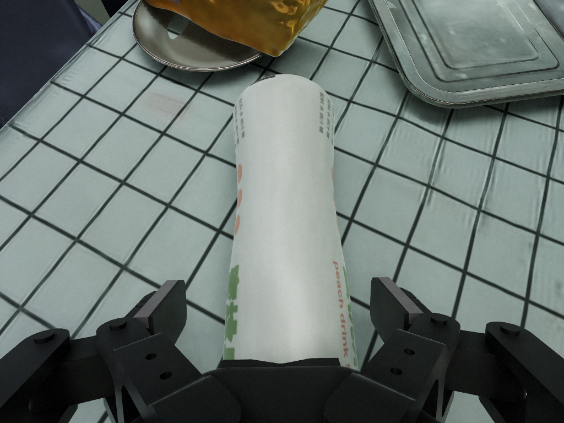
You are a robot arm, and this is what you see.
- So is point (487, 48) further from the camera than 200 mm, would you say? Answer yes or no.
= Yes.
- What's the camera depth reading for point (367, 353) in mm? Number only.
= 171
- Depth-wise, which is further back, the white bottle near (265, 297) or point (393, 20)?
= point (393, 20)
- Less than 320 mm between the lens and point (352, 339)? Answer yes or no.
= Yes.
